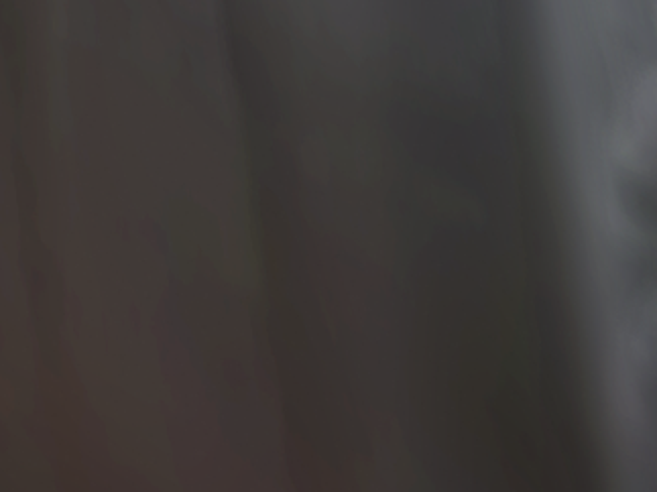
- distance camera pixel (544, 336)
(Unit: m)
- approx. 1.43 meters
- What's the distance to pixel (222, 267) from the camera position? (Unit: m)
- approx. 1.57 meters
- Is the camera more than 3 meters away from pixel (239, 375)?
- no
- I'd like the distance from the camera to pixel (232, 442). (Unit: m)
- approx. 1.62 meters
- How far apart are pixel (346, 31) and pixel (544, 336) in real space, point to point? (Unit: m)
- approx. 0.15 meters
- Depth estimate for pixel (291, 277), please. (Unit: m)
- approx. 1.54 meters
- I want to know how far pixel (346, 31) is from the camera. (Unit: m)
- approx. 1.42 meters
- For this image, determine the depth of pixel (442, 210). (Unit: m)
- approx. 1.43 meters
